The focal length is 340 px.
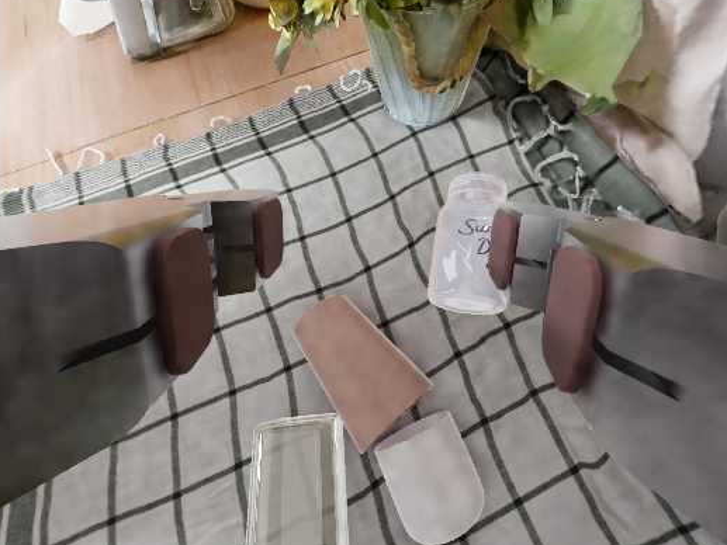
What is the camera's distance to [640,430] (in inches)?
2.09

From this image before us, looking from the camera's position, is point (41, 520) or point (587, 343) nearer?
point (587, 343)

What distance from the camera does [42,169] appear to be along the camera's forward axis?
0.454 metres

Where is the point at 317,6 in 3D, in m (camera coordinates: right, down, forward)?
(-0.028, -0.168, 0.204)

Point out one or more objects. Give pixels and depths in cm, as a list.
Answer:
- clear glass (281, 517): 25.1 cm
- reddish-brown cup (376, 374): 25.7 cm

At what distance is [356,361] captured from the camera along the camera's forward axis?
10.39 inches

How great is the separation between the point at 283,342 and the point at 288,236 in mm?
112

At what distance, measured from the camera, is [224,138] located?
42.6cm

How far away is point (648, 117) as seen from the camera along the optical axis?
10.88 inches

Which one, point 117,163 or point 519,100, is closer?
point 519,100

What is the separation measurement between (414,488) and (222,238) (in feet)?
0.705

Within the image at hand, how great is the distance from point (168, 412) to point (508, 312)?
0.334 meters

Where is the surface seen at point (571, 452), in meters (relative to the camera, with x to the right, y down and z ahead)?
(0.179, 0.152, 0.285)

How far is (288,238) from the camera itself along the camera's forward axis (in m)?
0.376

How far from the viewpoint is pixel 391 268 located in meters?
0.353

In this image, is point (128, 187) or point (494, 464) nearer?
point (494, 464)

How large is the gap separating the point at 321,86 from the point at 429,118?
0.162m

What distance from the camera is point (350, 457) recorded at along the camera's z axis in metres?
0.308
